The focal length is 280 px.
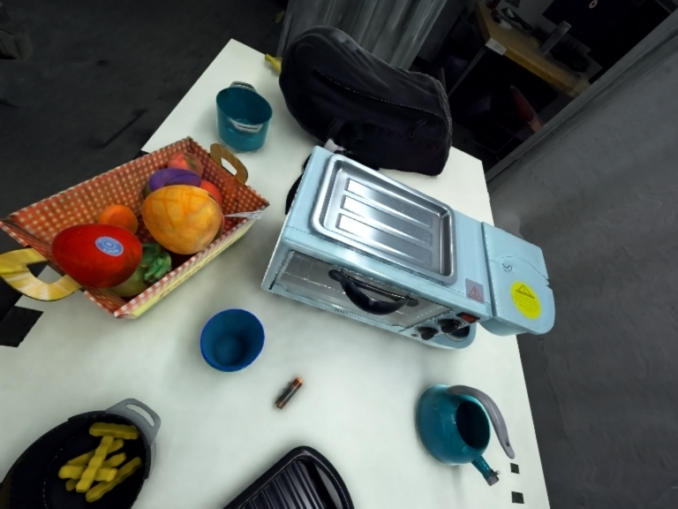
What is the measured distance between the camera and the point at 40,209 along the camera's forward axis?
1.156 ft

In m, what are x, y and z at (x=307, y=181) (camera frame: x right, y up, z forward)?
(-0.043, 0.100, 0.386)

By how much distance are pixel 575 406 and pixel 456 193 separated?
2.476 feet

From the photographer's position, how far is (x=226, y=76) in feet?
2.40

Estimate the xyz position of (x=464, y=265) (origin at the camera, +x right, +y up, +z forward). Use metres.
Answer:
(0.193, -0.017, 0.430)

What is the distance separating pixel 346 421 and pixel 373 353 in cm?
12.5

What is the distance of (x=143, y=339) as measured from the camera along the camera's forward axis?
40.6 centimetres

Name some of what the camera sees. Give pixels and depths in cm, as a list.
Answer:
- orange toy fruit (193,217): 35.3 cm
- yellow french fry (99,456): 31.2 cm
- metal tray (391,227): 41.3 cm
- cup (221,339): 42.7 cm
- light blue toaster oven (520,301): 43.2 cm
- black backpack (391,123): 66.7 cm

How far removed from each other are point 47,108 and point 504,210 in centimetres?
217.3

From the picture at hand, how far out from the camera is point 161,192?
0.35 meters

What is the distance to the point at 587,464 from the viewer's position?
0.79 meters

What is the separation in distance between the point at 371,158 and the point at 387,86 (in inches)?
6.61

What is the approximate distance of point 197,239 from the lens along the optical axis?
0.36m

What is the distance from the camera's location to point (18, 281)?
11.52 inches

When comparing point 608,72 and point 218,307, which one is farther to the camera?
point 608,72

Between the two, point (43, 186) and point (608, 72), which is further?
point (43, 186)

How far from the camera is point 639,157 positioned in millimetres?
848

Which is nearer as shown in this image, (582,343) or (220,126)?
(220,126)
